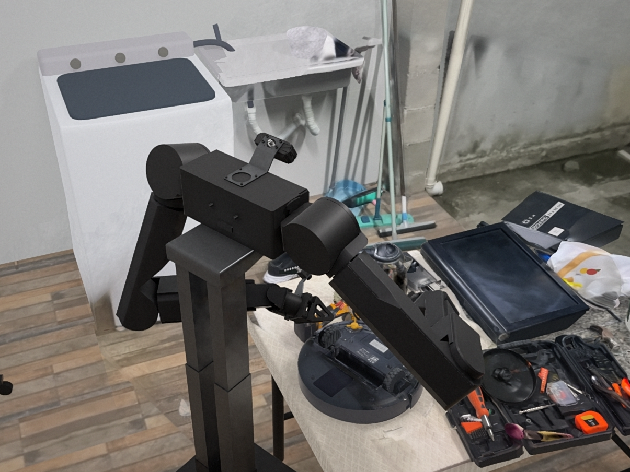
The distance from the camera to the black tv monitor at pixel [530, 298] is 217 cm.
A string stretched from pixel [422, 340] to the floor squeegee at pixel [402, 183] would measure 247 cm.
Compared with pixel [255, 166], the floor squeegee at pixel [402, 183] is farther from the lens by 225 cm.
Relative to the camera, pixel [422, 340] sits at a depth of 136 cm.
